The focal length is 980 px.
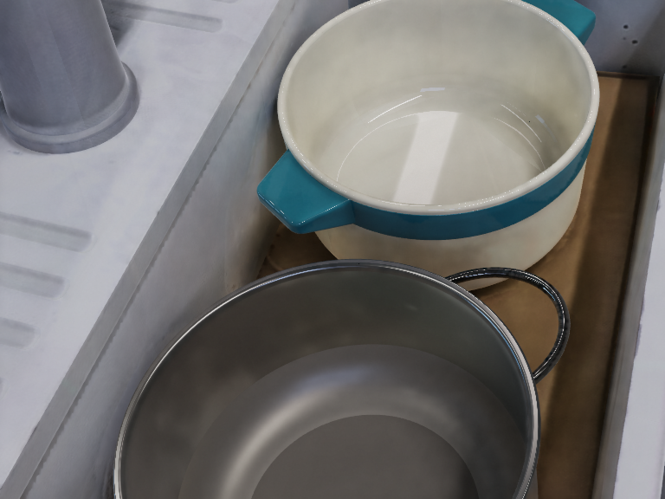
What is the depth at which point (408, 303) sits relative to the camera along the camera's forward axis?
339mm

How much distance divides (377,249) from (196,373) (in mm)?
84

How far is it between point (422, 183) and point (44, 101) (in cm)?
17.3

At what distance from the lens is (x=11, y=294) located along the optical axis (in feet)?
0.957

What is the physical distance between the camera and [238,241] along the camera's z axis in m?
0.397

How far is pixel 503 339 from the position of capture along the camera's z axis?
30.1cm

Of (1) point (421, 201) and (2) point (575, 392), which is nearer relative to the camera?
(2) point (575, 392)

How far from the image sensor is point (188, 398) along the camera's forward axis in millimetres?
341

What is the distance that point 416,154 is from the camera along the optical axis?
43.8cm

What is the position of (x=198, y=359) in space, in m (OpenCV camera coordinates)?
(-0.046, 0.038, 0.339)

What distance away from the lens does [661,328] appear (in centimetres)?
28.8

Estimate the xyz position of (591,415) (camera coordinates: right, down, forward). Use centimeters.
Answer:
(9.3, 5.9, 35.2)

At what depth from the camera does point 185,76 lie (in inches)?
13.81

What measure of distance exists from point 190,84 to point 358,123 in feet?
0.394

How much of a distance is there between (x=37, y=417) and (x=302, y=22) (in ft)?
0.719

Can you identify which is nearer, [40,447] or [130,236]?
[40,447]

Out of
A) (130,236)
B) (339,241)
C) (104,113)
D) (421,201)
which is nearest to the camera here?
(130,236)

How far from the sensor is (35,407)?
267 millimetres

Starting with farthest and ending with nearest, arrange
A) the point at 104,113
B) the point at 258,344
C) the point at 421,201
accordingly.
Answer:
the point at 421,201 → the point at 258,344 → the point at 104,113

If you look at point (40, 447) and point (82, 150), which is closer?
point (40, 447)

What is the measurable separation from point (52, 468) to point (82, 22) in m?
0.135

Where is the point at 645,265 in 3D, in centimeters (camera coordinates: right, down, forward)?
(10.1, 0.5, 31.6)
